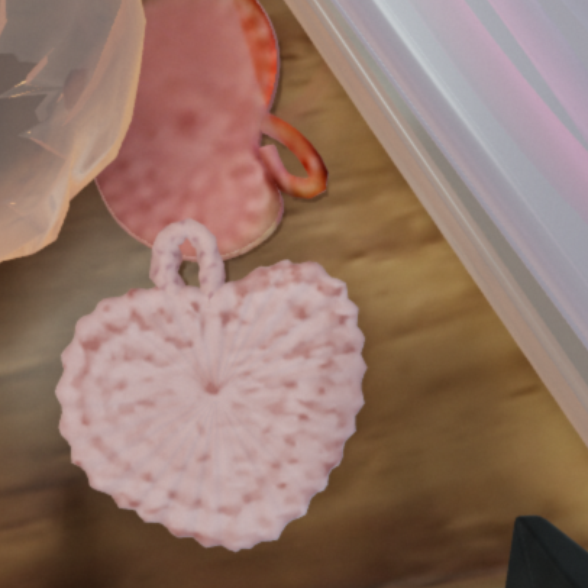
Estimate the camera's range to the pink crocheted applique at (203, 39). Report lengths in meters.
Approx. 0.146m.
Depth reading at the pink crocheted heart charm at (255, 404) (meters)?
Approx. 0.143m.
What depth does the camera see the spot at (145, 322) at (meters)?
Approx. 0.143m.
Is the spot at (246, 16) less than 0.4m out from the lens? (Y/N)
Y.
What depth does the camera see the spot at (220, 115) at (meters)?
Approx. 0.146m.
Report the depth value at the spot at (97, 359). Report lengths in meters.
Approx. 0.143m.
Please give distance of the pink crocheted heart charm at (255, 404) from the spot at (264, 71). Report lengths in meters.
Approx. 0.055m.
What's the depth to the spot at (213, 160) (meters)?
Approx. 0.146m.
